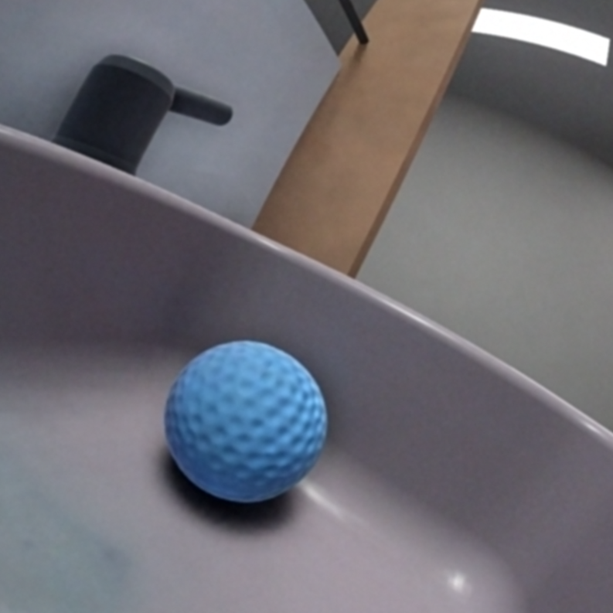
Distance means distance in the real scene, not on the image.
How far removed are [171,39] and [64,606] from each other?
206 millimetres

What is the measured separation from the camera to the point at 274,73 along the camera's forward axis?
0.595 ft

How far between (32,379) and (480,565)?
0.451 ft

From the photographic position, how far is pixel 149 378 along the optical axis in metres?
0.100

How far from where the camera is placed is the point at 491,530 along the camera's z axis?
71 mm

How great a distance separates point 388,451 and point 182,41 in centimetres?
20.3

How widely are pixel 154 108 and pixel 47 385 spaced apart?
9.4cm

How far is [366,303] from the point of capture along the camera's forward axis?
0.332ft

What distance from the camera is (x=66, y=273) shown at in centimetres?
6.8

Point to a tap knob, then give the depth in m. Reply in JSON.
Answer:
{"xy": [127, 123], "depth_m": 0.084}

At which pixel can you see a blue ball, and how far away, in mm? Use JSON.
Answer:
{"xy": [250, 416], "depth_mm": 60}

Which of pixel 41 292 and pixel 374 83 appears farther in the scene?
pixel 374 83

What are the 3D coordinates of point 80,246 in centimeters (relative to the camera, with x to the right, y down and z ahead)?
(-5.7, -1.6, 6.9)

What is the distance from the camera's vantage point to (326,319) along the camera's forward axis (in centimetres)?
10.5

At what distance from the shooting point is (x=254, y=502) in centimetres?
7.6

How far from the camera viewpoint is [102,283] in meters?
0.078

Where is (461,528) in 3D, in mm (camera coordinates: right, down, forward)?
(48, 66, 76)

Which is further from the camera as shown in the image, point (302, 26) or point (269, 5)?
point (302, 26)

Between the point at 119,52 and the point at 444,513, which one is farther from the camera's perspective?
the point at 119,52
